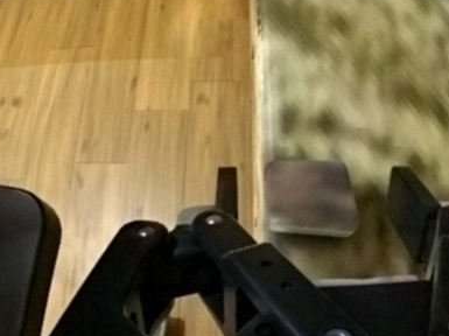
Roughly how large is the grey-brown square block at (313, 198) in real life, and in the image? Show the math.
Physical span ≈ 3.6 cm
Edge pixels: (265, 198), (354, 198)
Span in the image = 354 - 265 = 89 px
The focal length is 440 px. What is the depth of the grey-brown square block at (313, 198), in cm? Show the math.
Depth = focal length · physical span / span in the image = 440 · 3.6 / 89 = 17.8 cm
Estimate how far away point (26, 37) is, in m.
1.291
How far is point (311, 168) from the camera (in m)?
0.174
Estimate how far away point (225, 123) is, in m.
1.151
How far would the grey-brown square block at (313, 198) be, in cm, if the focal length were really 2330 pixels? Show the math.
Depth = focal length · physical span / span in the image = 2330 · 3.6 / 89 = 94.2 cm
